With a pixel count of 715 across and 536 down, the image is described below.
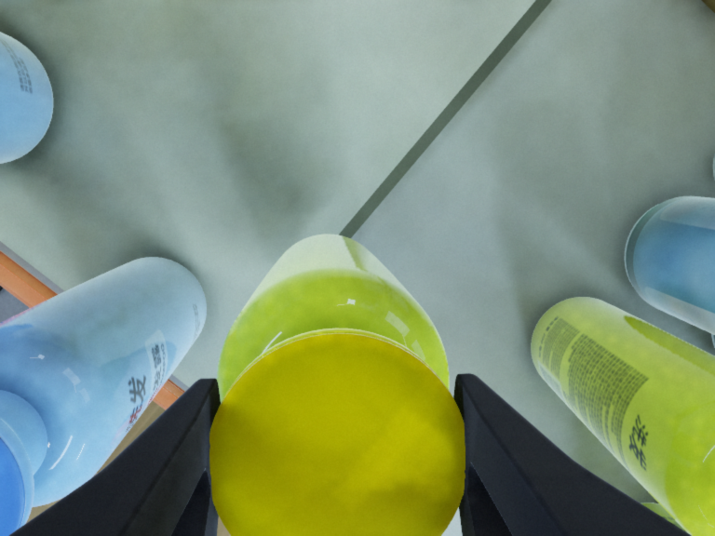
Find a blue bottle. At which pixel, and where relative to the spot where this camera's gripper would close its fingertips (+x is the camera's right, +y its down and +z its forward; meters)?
(97, 374), offset (-0.066, 0.006, 0.068)

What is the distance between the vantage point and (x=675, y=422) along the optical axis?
0.201 meters

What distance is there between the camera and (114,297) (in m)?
0.233

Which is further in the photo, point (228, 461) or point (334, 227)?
point (334, 227)

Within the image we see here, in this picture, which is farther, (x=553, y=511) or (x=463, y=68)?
(x=463, y=68)

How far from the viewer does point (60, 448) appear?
0.175 meters

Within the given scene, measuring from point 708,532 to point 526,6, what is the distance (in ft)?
0.754

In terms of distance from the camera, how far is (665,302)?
30.1 centimetres

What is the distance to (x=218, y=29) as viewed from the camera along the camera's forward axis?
0.312 m

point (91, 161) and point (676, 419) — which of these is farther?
point (91, 161)

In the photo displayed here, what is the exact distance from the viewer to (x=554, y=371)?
30.0 centimetres

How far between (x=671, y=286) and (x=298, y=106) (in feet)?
0.591

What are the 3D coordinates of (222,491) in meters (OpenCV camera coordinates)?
(-0.020, 0.034, 0.104)

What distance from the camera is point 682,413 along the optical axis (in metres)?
0.201

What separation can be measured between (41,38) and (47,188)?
67 millimetres

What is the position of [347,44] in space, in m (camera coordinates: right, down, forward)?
(-0.004, -0.102, 0.315)

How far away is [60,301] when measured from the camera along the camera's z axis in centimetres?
21.6

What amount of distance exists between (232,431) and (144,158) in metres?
0.243
